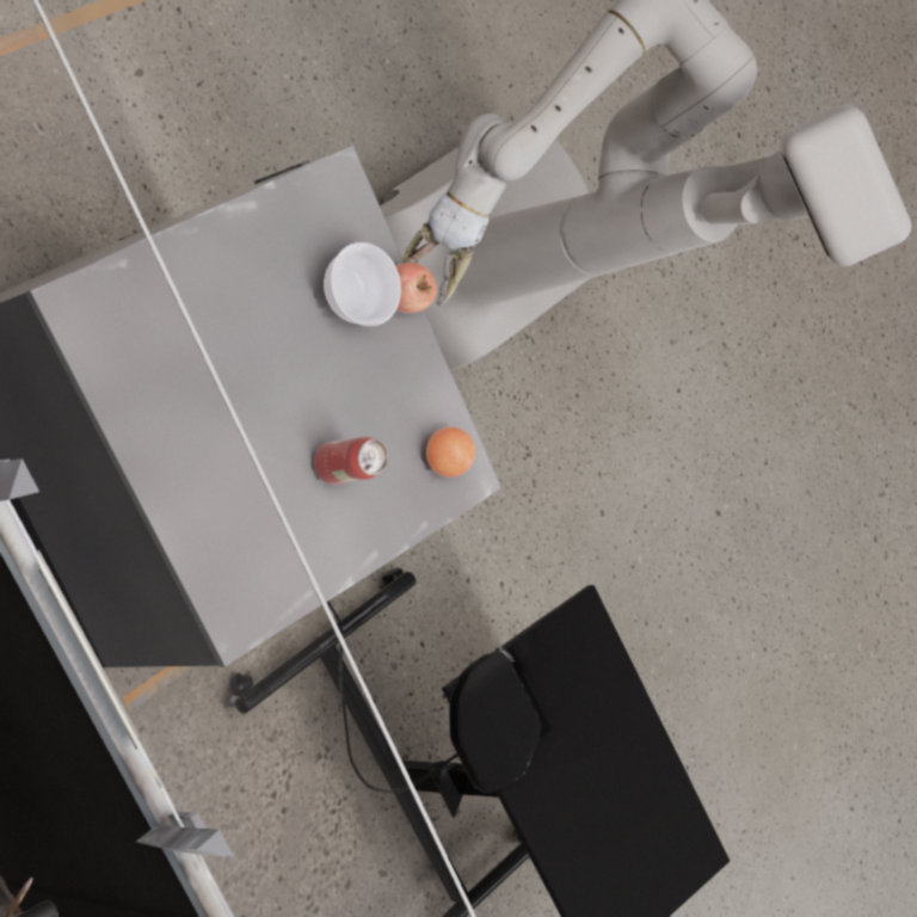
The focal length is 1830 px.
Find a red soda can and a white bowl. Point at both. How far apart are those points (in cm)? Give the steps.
Red soda can: pixel (361, 453), depth: about 268.9 cm
White bowl: pixel (371, 293), depth: about 284.9 cm
Difference across the image: about 25.0 cm
Depth difference = 284.9 - 268.9 = 16.0 cm
Total distance = sqrt(difference across the image^2 + depth difference^2) = sqrt(25.0^2 + 16.0^2) = 29.7 cm
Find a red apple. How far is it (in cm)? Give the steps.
Location: (420, 296)
Edge pixels: (415, 264), (417, 311)
Apparent span = sqrt((417 - 415)^2 + (311 - 264)^2) = 47 px
Real span: about 7.4 cm
Depth = focal length * real span / apparent span = 1830 * 7.4 / 47 = 288.1 cm
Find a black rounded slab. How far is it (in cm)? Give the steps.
Location: (497, 730)
Edge pixels: (468, 666), (516, 779)
Apparent span = sqrt((516 - 468)^2 + (779 - 666)^2) = 123 px
Real span: about 22.2 cm
Depth = focal length * real span / apparent span = 1830 * 22.2 / 123 = 330.3 cm
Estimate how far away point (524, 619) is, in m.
4.153
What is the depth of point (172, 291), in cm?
196.8
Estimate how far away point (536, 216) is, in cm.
348.8
